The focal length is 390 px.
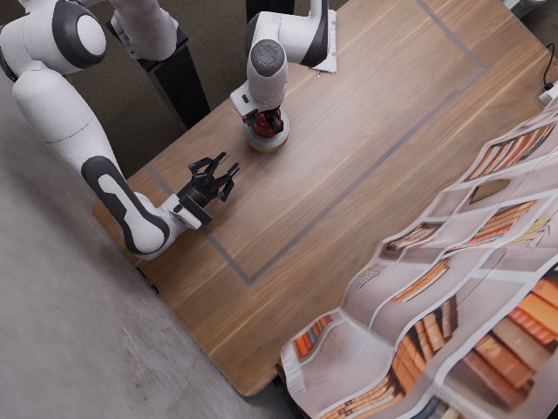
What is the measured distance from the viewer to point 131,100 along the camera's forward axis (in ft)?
6.942

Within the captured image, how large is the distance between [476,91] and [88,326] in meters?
1.292

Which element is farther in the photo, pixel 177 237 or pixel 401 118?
pixel 401 118

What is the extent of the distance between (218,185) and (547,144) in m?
0.776

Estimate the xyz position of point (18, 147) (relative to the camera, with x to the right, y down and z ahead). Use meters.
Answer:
(-0.698, -0.165, 1.040)

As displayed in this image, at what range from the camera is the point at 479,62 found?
128.6cm

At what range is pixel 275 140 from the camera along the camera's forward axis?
1.174 m

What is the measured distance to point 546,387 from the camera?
323mm

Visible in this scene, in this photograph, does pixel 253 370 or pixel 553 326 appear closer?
pixel 553 326

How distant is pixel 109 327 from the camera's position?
0.761 m

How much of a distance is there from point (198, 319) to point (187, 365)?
19.1 cm

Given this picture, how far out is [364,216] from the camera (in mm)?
1206

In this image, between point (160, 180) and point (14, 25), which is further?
point (160, 180)

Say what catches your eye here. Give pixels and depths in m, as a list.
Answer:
- white power strip [551, 92]: 1.231 m

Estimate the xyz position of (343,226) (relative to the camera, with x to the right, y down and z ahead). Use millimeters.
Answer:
(198, 53, 1199)

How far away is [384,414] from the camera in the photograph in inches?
18.69

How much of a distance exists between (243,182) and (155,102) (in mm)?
1186

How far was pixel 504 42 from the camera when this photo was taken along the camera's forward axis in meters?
1.298
